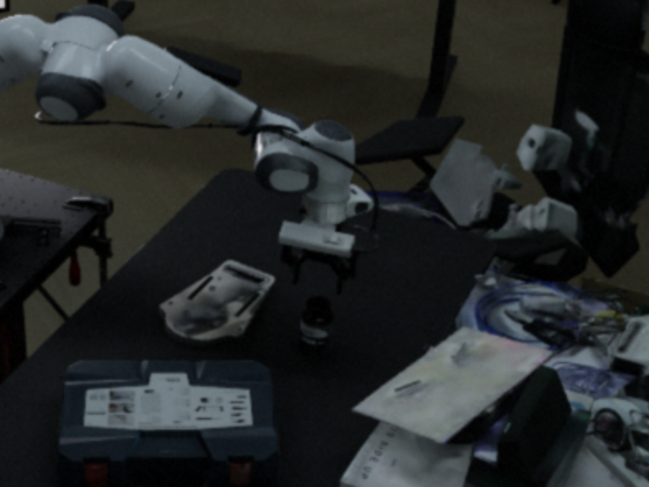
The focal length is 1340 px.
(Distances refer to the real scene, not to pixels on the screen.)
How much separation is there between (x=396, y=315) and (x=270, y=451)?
596mm

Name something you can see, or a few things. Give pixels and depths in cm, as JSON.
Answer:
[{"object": "silver plate", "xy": [219, 301], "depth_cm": 271.8}, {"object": "white flat panel", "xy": [459, 374], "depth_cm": 232.2}, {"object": "black box", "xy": [511, 428], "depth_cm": 212.7}, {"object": "dark blue case", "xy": [184, 405], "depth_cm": 234.0}, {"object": "bottle", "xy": [317, 328], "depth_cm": 257.5}]

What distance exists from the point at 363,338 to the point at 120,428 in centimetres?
60.7

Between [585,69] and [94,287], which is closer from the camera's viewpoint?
[585,69]

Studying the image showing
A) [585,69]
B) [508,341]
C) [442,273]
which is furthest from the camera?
[585,69]

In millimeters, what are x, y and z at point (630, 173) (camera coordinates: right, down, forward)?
(806, -184, 3525)

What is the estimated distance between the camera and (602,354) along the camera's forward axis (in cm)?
274.1

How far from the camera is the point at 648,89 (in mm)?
3394

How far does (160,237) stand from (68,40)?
750 mm

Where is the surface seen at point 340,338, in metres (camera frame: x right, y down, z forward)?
(0.033, 0.190, 2.682)

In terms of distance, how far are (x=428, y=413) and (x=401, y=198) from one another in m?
1.363

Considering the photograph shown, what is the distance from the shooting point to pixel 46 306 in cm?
392.6

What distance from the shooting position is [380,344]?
2673 millimetres

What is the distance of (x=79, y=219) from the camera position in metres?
2.819

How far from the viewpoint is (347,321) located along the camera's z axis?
2.730 meters

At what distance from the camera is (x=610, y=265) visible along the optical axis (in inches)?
143.63

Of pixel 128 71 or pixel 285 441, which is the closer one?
pixel 128 71

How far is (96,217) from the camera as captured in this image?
9.345 feet
